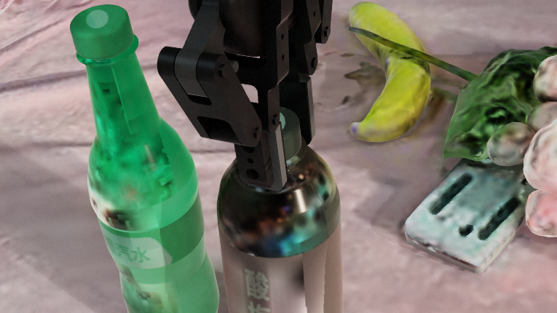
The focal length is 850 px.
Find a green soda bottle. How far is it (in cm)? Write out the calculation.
Location: (145, 230)
Edge pixels: (94, 210), (197, 176)
Size in pixels = √((197 − 94)² + (210 − 176)²) = 108 px
Actual size ≈ 6.1 cm
Distance = focal length × actual size ÷ size in pixels = 850 × 6.1 ÷ 108 = 48.0 cm
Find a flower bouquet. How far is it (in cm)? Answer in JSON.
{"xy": [505, 107], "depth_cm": 61.1}
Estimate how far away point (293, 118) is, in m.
0.403
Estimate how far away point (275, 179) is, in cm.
39.4
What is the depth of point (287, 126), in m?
0.399
